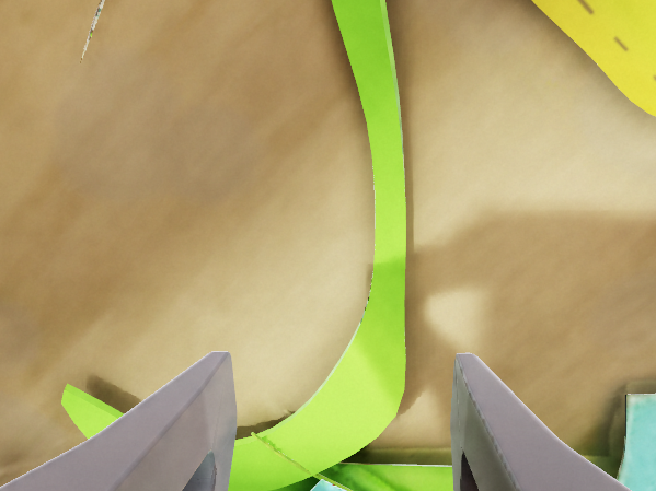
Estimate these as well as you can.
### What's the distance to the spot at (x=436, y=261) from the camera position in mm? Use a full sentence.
The z-distance from the camera to the spot at (x=436, y=261) is 147mm.

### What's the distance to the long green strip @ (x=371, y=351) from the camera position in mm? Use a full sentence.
The z-distance from the camera to the long green strip @ (x=371, y=351) is 151mm.

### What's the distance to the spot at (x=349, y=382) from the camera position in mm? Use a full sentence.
The z-distance from the camera to the spot at (x=349, y=382) is 152mm.

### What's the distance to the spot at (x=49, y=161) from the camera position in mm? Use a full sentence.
The z-distance from the camera to the spot at (x=49, y=161) is 140mm.

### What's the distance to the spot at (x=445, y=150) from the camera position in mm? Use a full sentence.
The z-distance from the camera to the spot at (x=445, y=150) is 135mm.

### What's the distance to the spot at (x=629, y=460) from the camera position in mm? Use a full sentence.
The z-distance from the camera to the spot at (x=629, y=460) is 153mm.

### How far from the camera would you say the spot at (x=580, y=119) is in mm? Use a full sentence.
Along the camera's viewing axis, the spot at (x=580, y=119) is 131mm out.

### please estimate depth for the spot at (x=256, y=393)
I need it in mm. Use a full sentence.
The range from the camera to the spot at (x=256, y=393) is 165mm.

